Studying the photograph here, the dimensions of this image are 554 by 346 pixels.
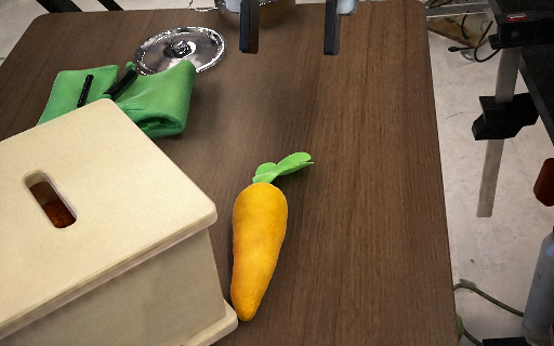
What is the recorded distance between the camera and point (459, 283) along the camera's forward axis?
53.30 inches

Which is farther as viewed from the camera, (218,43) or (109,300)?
(218,43)

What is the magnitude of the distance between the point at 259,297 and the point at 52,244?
0.479 feet

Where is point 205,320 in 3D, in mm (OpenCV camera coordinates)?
(-46, 95, 451)

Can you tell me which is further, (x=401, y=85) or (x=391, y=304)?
(x=401, y=85)

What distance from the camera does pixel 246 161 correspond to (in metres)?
0.593

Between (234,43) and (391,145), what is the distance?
23.4 cm

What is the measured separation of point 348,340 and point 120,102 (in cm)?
31.0

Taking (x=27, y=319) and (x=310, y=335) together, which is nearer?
(x=27, y=319)

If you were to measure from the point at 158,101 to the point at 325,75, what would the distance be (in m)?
0.167

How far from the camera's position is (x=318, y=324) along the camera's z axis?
461mm

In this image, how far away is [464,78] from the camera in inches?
73.95

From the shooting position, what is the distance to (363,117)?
62.2 centimetres

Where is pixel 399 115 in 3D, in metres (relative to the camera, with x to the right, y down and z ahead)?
(0.108, -0.051, 0.619)

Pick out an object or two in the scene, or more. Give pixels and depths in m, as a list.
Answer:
- carrot plushie (263, 231): 0.487 m

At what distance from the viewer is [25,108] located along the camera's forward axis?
687 millimetres

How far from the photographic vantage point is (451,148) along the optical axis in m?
1.668

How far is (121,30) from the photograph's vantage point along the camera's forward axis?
0.784 meters
